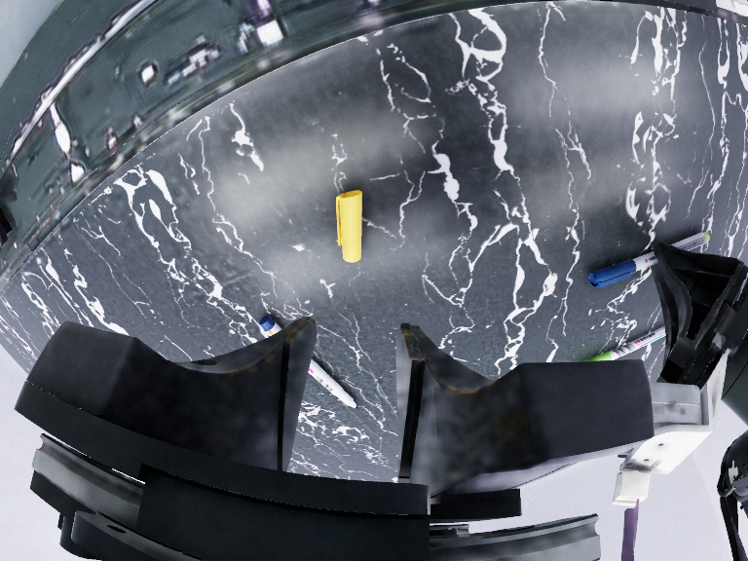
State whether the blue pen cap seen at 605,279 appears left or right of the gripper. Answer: right
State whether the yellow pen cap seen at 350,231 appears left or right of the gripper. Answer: left
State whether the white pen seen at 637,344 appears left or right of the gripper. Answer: right
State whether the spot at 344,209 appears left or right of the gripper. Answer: left
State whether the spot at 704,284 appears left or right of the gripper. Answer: right
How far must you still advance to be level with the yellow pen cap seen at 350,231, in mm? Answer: 54
